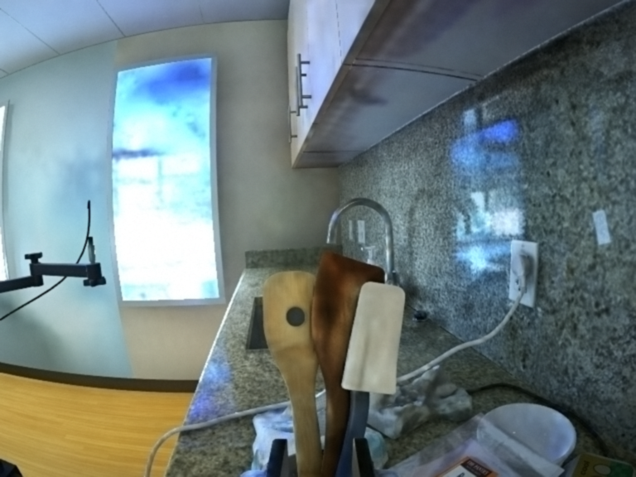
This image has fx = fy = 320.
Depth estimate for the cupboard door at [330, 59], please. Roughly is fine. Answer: It's 60 cm away.
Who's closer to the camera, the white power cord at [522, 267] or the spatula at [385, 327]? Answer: The spatula, I think.
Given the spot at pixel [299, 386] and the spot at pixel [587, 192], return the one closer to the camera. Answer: That's the spot at pixel [299, 386].
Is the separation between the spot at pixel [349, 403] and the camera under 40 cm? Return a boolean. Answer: True
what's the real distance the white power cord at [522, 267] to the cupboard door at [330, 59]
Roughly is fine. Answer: Roughly 55 cm in a straight line.
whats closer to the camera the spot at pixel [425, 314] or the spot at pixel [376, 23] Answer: The nearer one is the spot at pixel [376, 23].
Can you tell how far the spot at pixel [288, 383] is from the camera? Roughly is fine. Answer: Roughly 25 cm from the viewpoint.
